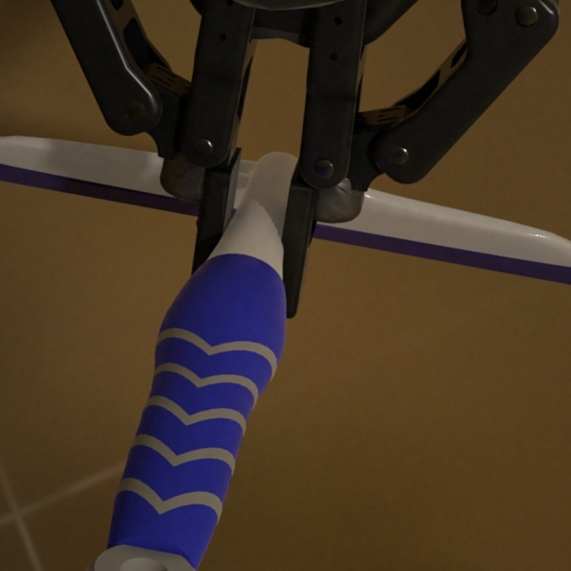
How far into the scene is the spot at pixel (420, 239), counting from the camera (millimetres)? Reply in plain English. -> The photo places the spot at pixel (420, 239) at a depth of 672 mm.
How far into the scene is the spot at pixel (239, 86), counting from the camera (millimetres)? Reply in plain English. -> The photo places the spot at pixel (239, 86) at a depth of 571 mm.
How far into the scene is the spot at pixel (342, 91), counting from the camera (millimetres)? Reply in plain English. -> The photo places the spot at pixel (342, 91) at a depth of 564 mm.
